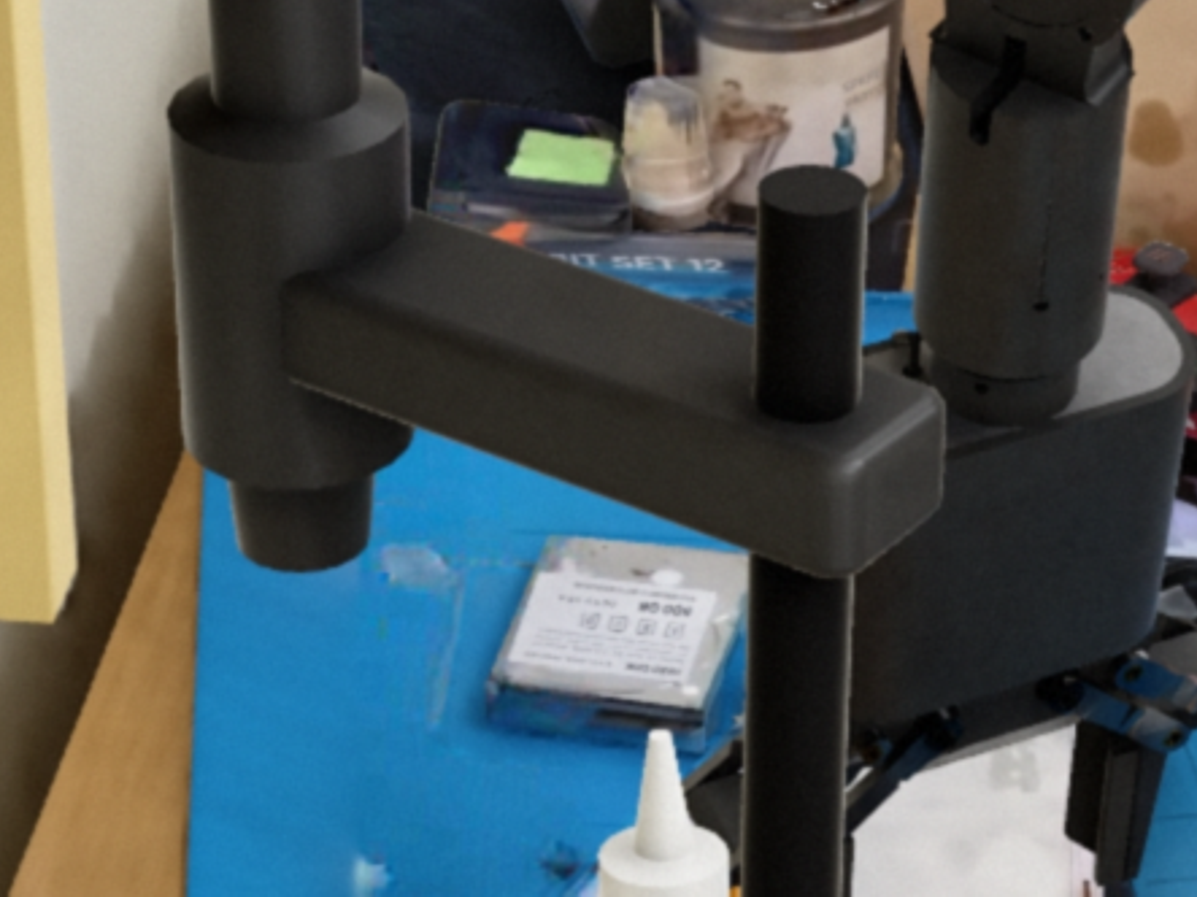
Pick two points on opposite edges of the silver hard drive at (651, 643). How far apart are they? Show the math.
Actual size ≈ 7.3 cm
Edges: (511, 624), (732, 654)
Size in the image = √((732 - 511)² + (654 - 624)²) = 223 px
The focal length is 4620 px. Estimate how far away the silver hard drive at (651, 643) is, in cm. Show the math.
Depth = focal length × actual size / size in the image = 4620 × 7.3 / 223 = 151.2 cm
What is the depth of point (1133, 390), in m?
1.124
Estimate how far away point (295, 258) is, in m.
0.908
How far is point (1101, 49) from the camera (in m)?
1.039
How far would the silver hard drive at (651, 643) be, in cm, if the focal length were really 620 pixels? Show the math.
Depth = focal length × actual size / size in the image = 620 × 7.3 / 223 = 20.3 cm
